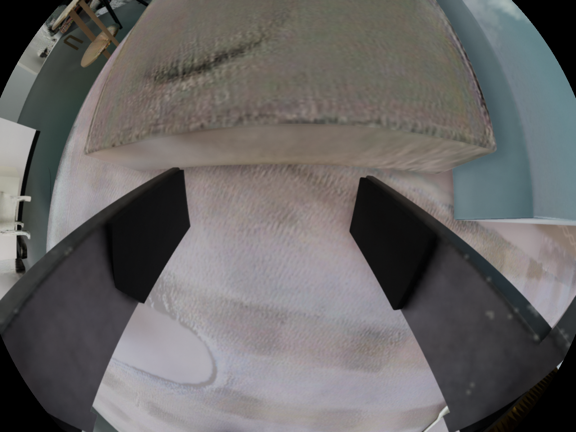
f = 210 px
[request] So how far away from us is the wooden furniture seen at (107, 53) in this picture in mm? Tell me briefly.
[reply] Approximately 866 mm.
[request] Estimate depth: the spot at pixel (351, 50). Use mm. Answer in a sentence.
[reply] I'd say 58 mm.
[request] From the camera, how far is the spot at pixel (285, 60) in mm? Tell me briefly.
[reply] Looks like 60 mm.
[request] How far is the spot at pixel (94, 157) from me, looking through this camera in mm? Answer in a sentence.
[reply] Its depth is about 77 mm.
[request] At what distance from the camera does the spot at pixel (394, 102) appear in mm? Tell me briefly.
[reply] About 56 mm.
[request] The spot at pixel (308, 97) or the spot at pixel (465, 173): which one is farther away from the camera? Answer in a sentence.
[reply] The spot at pixel (465, 173) is further.
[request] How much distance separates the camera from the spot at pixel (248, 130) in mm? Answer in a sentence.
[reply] The depth is 65 mm.
